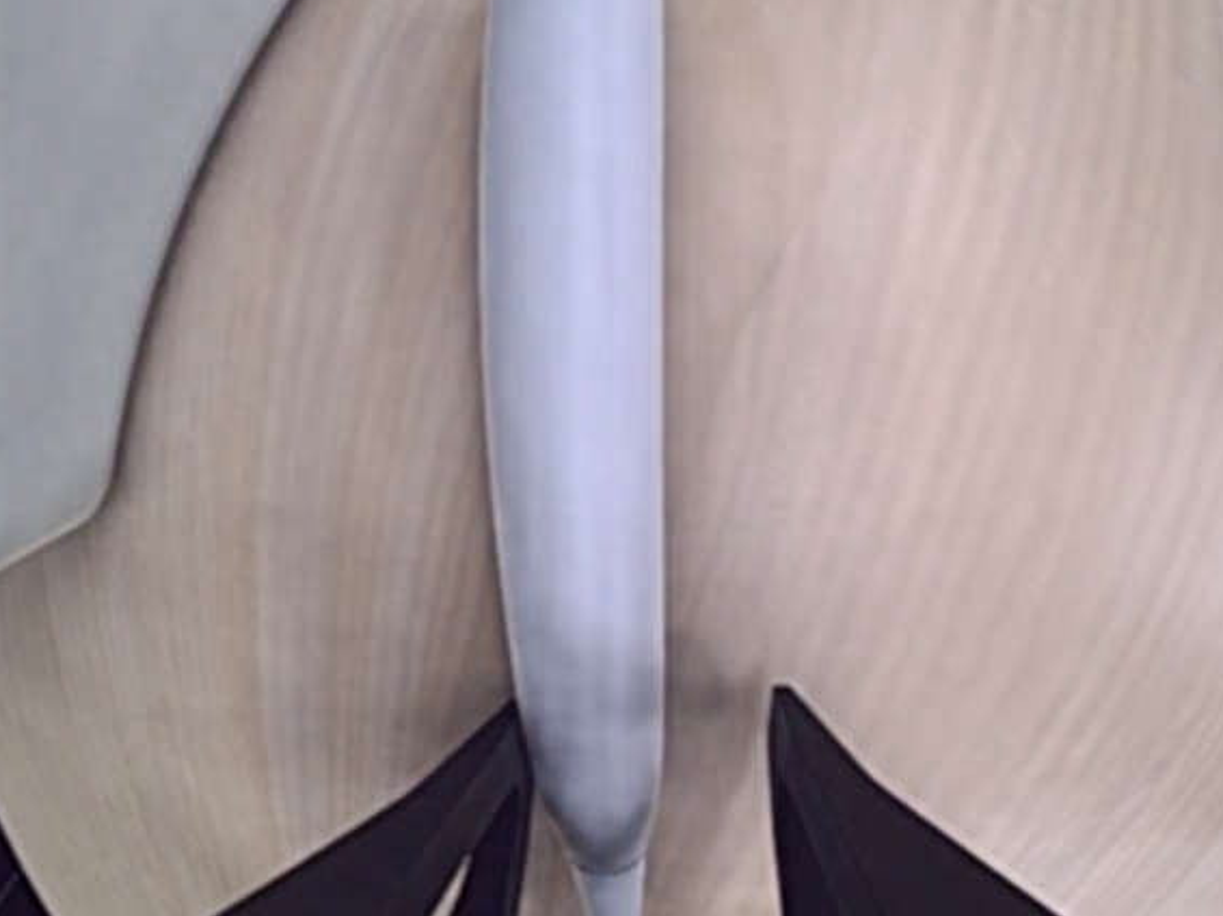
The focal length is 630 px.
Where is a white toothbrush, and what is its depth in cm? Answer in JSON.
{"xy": [571, 27], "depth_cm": 5.7}
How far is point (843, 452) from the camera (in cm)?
10.0
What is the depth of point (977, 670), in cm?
11.5
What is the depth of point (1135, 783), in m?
0.129
